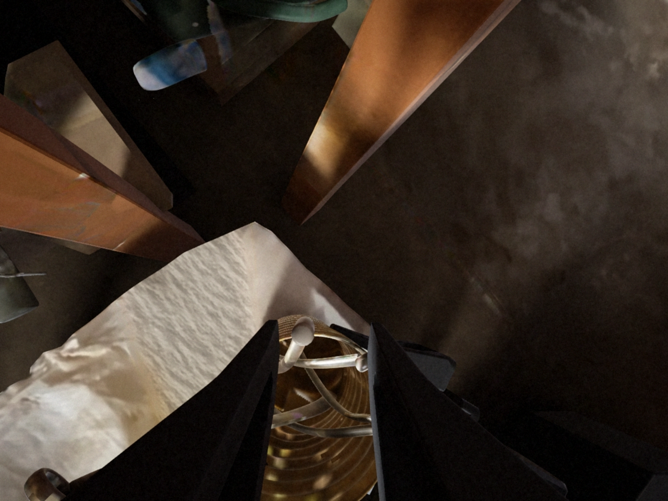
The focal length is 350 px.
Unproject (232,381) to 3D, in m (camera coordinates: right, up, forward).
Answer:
(-0.020, -0.026, 0.071)

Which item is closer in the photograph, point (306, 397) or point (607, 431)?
point (306, 397)

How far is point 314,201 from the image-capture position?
0.47 meters

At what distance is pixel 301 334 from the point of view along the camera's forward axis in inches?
4.49

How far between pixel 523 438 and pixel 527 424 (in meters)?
0.03

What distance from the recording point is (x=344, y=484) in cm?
18.7

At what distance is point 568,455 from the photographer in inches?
20.08

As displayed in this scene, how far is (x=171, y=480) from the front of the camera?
1.84 inches

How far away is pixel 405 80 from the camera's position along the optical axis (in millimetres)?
204

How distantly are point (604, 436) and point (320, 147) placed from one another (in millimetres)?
591

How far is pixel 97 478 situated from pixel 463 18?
19.1cm

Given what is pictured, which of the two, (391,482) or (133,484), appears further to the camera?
(391,482)

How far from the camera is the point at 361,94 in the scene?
244 mm

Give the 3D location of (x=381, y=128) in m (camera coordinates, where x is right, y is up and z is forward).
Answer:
(0.034, 0.087, 0.253)

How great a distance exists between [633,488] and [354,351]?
45.2cm

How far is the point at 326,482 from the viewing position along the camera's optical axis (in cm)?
19.7

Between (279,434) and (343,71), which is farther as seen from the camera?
(279,434)
